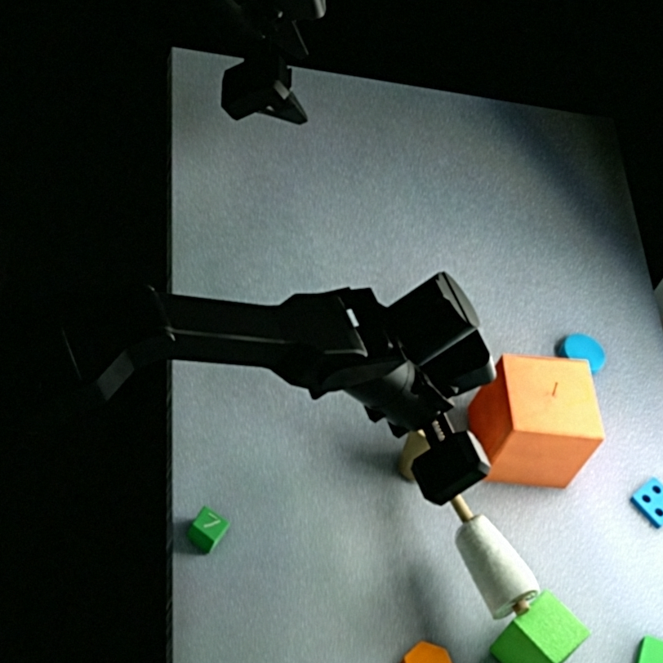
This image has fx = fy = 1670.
### How far away does the small green cube @ <210, 526> sit from the point where this was shot? No need to be exact.
1.6 m.

### what's the real distance the green textured block @ <553, 638> to the blue square block @ <652, 505>
No need to be exact.
0.3 m.

### Depth to the green textured block @ <553, 638>, please. No need to be exact.
1.6 m.

